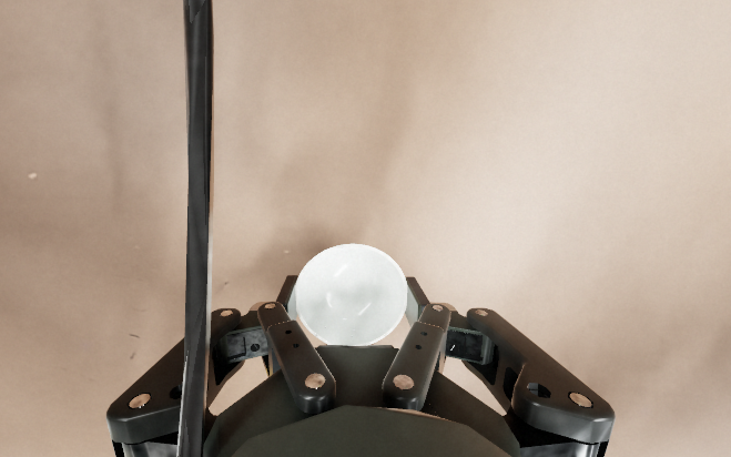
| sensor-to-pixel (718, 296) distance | 10 in |
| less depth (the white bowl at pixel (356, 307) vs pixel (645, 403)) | the white bowl at pixel (356, 307) |
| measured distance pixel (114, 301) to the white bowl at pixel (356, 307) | 7 in |
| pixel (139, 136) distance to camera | 7 in |
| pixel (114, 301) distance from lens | 8 in |
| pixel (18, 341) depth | 8 in |
